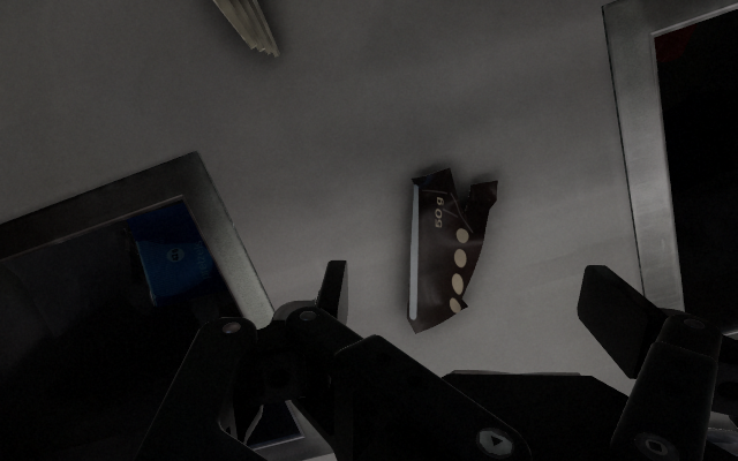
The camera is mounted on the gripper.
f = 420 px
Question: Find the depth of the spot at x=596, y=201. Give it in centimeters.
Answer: Looks like 19.6 centimeters.

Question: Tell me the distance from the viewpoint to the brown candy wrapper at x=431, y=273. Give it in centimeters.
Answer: It's 19.6 centimeters away.

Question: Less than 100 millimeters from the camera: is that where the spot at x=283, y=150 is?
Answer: No

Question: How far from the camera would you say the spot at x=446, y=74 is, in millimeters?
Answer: I'd say 180 millimeters.

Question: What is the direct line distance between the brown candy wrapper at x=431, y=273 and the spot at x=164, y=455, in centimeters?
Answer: About 14.2 centimeters apart.

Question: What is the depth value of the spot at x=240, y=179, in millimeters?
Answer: The depth is 199 millimeters.

